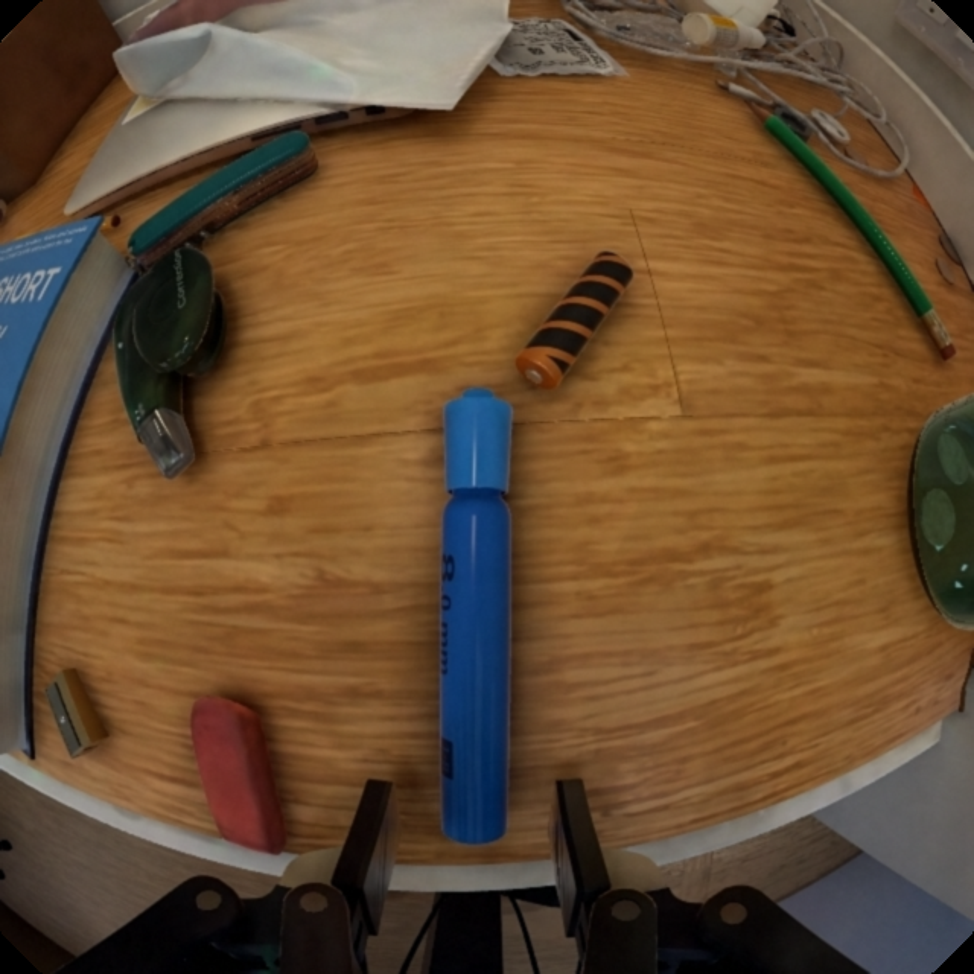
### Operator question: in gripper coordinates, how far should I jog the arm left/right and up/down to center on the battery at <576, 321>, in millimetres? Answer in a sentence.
The in-plane displacement from the gripper axis to the battery at <576, 321> amounts to 28 millimetres right and 127 millimetres up.

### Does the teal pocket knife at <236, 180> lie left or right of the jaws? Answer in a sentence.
To line up with the teal pocket knife at <236, 180>, the gripper must shift left.

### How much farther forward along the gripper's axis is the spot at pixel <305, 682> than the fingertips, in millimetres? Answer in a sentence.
Only counting the approach direction, the spot at pixel <305, 682> is forward of the fingertip plane by 21 millimetres.

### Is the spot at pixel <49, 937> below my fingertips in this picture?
Yes.

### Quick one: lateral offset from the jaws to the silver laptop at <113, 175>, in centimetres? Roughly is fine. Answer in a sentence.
To line the gripper up with the silver laptop at <113, 175>, it needs to move 20 centimetres left.

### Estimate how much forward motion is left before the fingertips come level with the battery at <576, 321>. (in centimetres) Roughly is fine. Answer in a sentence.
To be level with the battery at <576, 321>, the gripper must still advance 3 centimetres.

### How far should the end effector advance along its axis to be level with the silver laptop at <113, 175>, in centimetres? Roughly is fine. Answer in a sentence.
In the gripper's forward direction, the gap from the tips to the silver laptop at <113, 175> measures 6 centimetres.

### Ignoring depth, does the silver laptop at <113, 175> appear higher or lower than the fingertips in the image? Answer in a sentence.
In the image, the silver laptop at <113, 175> appears higher than the fingertips.

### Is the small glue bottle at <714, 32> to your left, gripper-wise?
No

